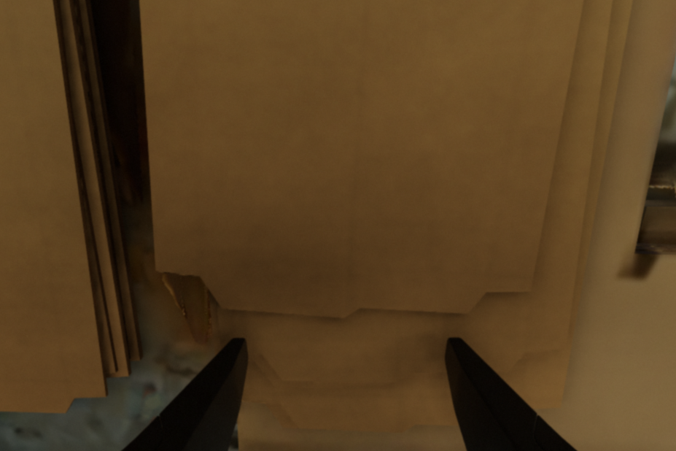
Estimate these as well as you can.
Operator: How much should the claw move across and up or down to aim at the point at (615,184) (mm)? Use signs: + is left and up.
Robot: (-91, 48)
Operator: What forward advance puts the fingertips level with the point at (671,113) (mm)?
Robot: 63
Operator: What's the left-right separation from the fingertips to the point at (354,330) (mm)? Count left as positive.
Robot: -3
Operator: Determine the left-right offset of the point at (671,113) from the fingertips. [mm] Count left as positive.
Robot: -133
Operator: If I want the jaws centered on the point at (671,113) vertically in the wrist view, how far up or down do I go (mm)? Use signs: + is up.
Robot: 65
